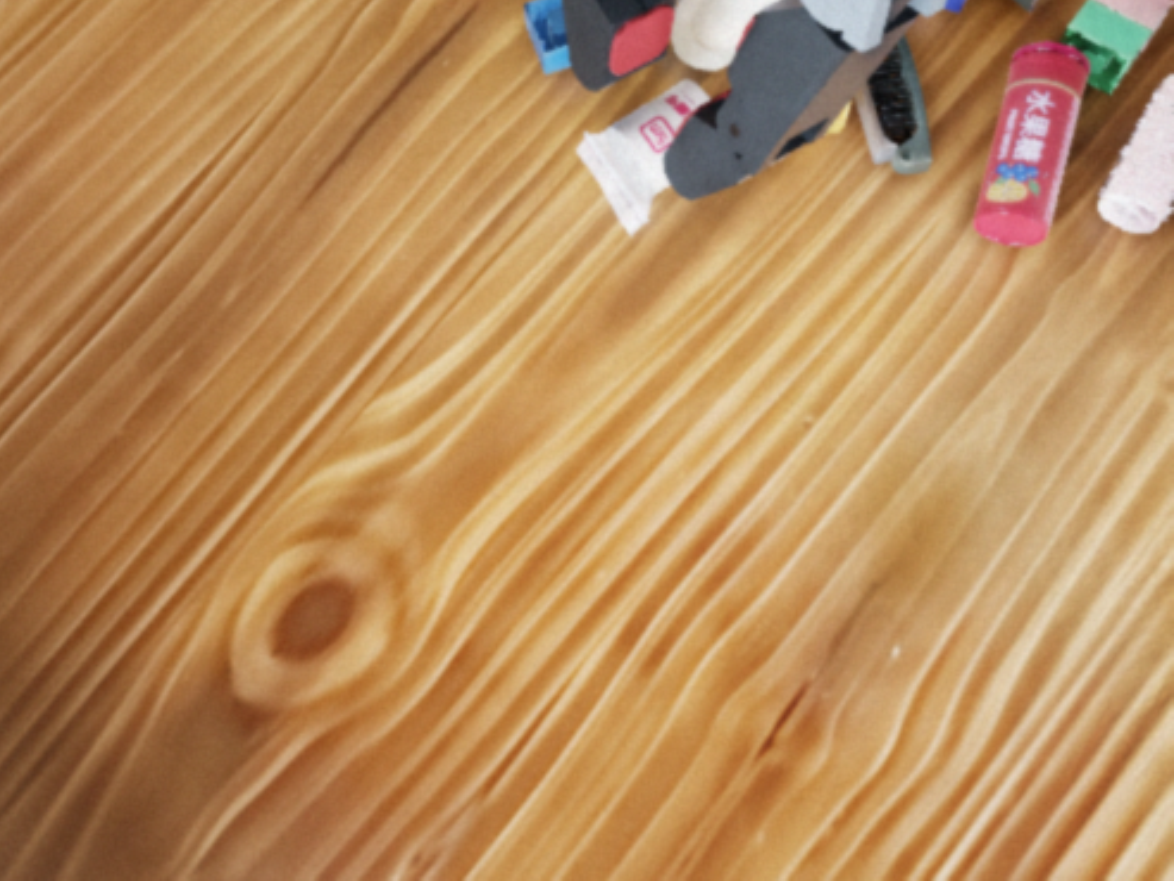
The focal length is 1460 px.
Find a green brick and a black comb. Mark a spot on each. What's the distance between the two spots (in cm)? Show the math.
Green brick: at (1096, 27), depth ≈ 67.0 cm
Black comb: at (870, 110), depth ≈ 68.6 cm
Difference across the image ≈ 10.5 cm
Depth difference = 68.6 - 67.0 = 1.6 cm
Total distance = √(difference across the image² + depth difference²) = √(10.5² + 1.6²) = 10.6 cm
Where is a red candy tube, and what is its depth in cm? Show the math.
Position in the image: (1020, 170)
Opposite edges: (1005, 245), (1056, 43)
Size in pixels = √((1056 - 1005)² + (245 - 43)²) = 208 px
Physical size ≈ 9.5 cm
Distance from the camera = focal length · physical size / size in pixels = 1460 · 9.5 / 208 = 66.7 cm
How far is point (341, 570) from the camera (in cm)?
65.7
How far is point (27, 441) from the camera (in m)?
0.700
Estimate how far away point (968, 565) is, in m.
0.621
